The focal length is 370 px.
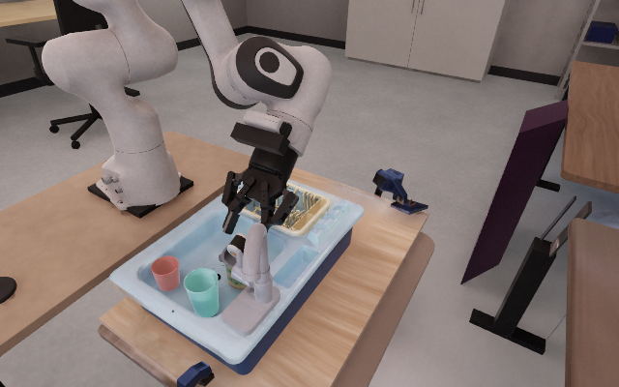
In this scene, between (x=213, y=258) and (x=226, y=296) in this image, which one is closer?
(x=226, y=296)

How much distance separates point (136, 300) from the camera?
545 mm

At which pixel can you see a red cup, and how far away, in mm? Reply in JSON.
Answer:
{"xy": [170, 264], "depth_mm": 630}

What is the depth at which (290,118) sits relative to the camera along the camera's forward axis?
0.601 meters

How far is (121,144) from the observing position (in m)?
0.809

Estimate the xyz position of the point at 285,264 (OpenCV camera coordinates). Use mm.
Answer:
(-39, 118, 611)

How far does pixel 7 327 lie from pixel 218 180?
0.537 metres

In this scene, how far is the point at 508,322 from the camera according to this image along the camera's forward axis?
133.7 centimetres

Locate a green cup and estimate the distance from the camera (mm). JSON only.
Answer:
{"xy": [203, 288], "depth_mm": 592}

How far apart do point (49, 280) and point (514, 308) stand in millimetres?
1378

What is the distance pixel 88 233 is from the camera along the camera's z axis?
820mm

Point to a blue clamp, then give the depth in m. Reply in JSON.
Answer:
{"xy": [386, 183], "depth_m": 0.863}

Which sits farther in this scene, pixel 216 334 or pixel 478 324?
pixel 478 324

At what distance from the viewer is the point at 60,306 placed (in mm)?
670

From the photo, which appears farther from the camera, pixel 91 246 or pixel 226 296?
pixel 91 246

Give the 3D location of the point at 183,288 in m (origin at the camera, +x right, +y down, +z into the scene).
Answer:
(-0.216, 0.163, 0.627)

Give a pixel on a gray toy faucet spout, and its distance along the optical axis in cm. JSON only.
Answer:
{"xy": [253, 243], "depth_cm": 41.1}

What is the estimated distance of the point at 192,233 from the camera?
0.676 m

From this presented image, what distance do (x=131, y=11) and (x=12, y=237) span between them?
553 mm

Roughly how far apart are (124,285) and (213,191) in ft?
1.427

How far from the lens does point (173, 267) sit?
0.632 metres
